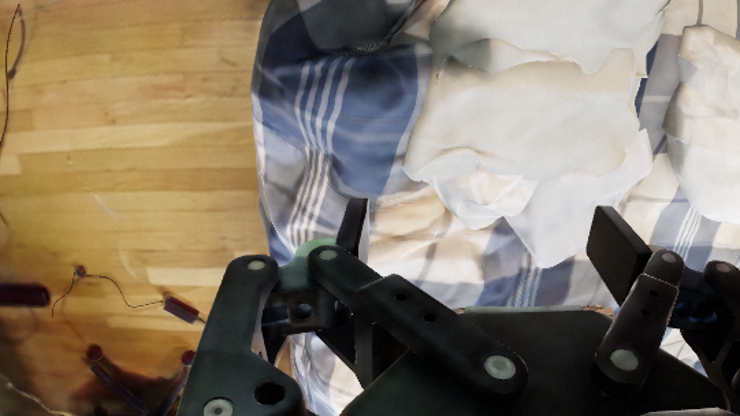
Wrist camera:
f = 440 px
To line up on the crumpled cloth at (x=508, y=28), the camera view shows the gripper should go up.
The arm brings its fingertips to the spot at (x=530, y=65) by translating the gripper 2.8 in right, 1.4 in up and 7.5 in forward.
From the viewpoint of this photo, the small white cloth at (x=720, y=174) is 15.2 in away.
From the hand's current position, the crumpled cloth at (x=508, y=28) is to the right.
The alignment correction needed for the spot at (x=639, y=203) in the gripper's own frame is 11.1 in right and 5.4 in down.
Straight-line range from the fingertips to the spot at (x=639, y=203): 17.5 in.
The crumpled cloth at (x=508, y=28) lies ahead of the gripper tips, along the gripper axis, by 7.2 in.
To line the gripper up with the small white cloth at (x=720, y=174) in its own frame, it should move 12.7 in right and 2.3 in down.
